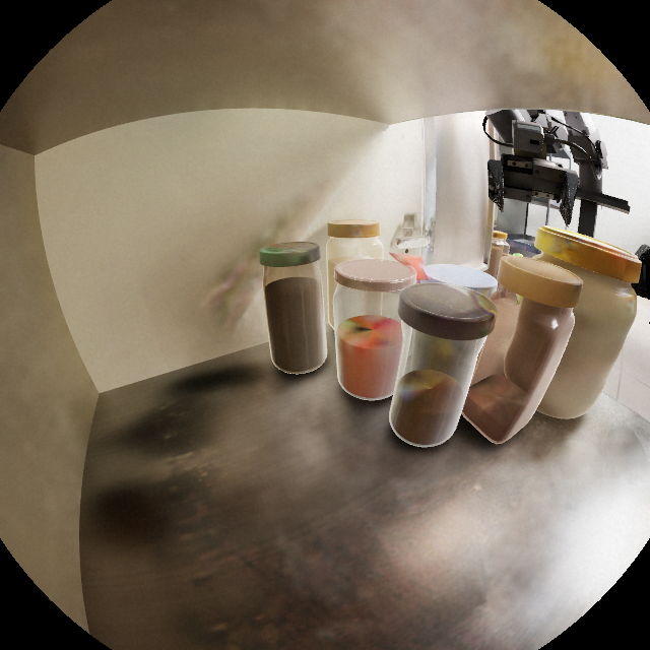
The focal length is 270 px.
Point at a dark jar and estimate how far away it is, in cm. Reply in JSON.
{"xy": [295, 335], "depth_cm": 25.6}
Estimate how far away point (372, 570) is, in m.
0.11
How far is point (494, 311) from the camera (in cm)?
13.8
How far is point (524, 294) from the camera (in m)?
0.13
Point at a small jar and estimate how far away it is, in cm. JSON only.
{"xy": [448, 354], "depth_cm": 14.3}
